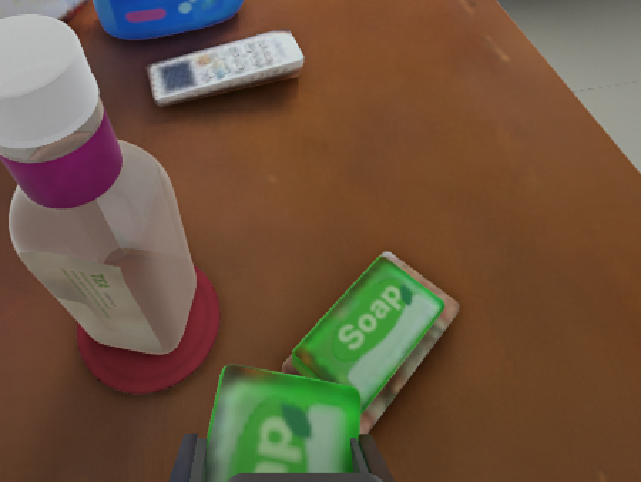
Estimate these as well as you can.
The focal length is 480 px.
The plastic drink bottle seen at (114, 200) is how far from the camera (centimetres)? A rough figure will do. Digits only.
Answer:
17
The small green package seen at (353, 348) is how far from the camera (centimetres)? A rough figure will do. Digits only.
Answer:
27
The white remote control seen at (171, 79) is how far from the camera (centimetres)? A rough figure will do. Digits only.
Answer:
38
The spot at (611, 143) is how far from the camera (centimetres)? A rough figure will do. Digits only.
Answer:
42
